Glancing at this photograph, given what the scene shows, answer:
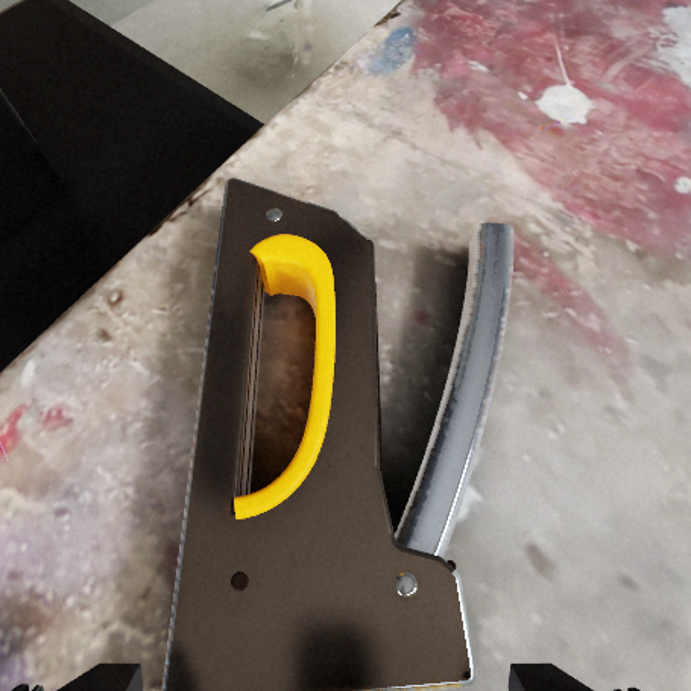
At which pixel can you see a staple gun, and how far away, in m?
(278,579), 0.133 m

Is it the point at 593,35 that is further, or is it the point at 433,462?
the point at 593,35

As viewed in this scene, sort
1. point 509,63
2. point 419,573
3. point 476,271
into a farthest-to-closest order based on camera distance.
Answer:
point 509,63 > point 476,271 > point 419,573

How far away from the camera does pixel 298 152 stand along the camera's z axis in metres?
0.228

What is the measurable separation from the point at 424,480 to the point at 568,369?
7.6 cm

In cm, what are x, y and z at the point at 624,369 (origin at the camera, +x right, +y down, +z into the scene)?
(10.2, 0.9, 18.6)

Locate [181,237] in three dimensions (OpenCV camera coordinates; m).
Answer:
(-0.069, -0.045, 0.207)

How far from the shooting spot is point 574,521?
163mm

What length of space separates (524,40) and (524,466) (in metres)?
0.224

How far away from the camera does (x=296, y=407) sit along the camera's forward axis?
17.7 centimetres

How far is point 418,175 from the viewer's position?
0.732ft

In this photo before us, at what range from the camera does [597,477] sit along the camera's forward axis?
6.66 inches

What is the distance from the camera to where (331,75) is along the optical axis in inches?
9.83

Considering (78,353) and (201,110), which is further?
(201,110)

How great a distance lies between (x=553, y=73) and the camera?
0.252 m

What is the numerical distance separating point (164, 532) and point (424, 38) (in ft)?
0.866

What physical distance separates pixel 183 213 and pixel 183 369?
73mm

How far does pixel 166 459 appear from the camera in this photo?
6.63 inches
